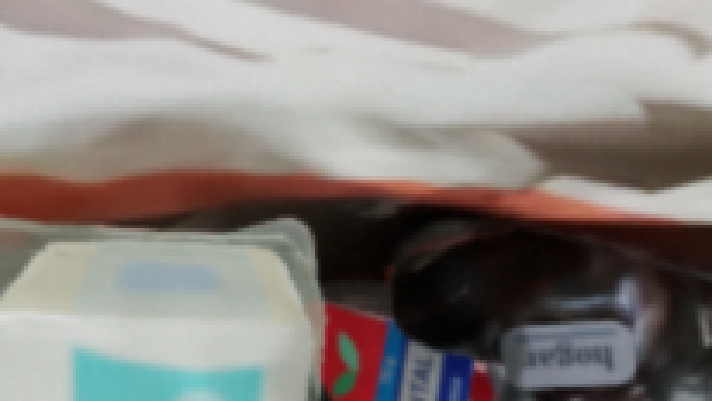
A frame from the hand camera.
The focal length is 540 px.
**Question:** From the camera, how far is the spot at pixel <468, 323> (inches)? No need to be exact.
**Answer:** around 9 in

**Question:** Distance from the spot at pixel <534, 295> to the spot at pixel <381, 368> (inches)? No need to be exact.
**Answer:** around 3 in

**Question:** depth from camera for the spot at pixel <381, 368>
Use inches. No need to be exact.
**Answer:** around 11 in

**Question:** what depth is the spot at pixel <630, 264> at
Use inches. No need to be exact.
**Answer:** around 10 in

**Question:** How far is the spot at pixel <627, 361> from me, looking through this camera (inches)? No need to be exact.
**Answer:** around 9 in

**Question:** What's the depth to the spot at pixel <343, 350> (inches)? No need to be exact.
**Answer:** around 11 in

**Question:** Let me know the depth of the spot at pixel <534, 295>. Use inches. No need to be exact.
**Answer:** around 9 in

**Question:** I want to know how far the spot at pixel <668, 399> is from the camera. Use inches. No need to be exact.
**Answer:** around 10 in

